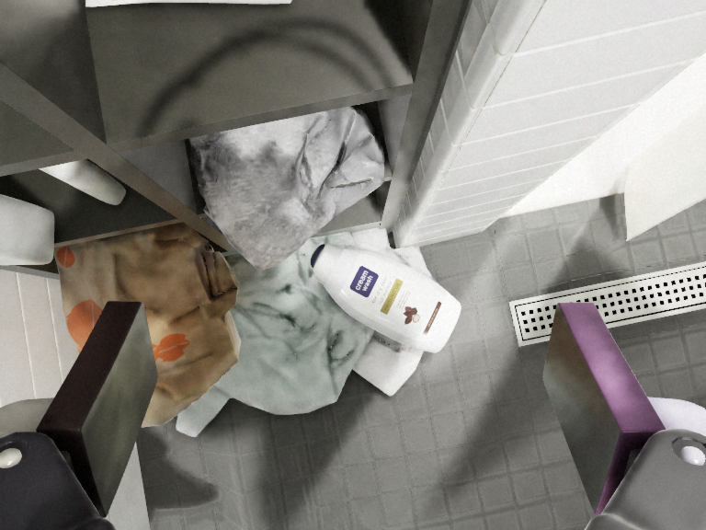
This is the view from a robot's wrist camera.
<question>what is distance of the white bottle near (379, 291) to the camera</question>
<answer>Around 0.950 m</answer>
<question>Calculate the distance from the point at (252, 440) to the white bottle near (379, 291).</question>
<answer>Around 0.310 m</answer>
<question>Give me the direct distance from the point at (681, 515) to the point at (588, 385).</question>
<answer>Around 0.033 m</answer>
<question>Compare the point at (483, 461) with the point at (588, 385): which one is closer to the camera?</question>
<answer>The point at (588, 385)</answer>
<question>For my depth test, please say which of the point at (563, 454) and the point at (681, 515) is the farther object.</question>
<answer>The point at (563, 454)</answer>
